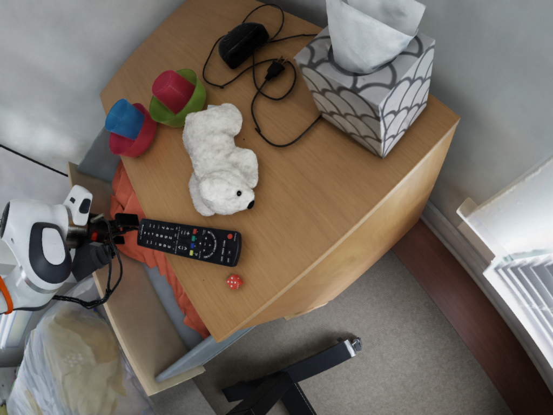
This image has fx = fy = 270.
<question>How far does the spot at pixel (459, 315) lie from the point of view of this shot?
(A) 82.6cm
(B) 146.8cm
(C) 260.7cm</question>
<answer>A</answer>
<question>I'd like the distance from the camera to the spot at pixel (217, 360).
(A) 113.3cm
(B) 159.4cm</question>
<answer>A</answer>
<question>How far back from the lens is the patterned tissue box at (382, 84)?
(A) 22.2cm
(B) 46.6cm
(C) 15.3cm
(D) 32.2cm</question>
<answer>A</answer>
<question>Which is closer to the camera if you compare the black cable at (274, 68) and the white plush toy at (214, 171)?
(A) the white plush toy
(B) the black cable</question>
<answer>A</answer>
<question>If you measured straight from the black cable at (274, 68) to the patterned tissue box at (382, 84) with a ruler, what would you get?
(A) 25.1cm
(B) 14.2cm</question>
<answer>A</answer>
